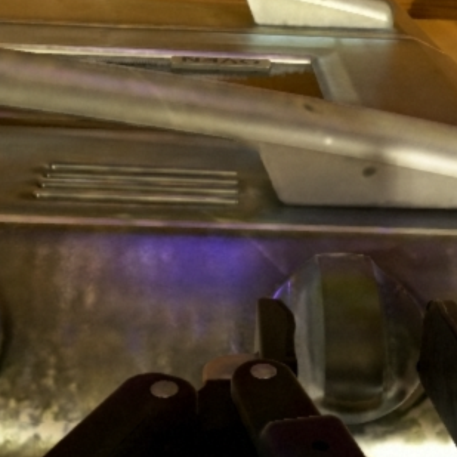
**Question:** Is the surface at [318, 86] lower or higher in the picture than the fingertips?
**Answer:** The surface at [318, 86] is higher in the picture.

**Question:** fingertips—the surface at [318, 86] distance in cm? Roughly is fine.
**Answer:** 25 centimeters, roughly.

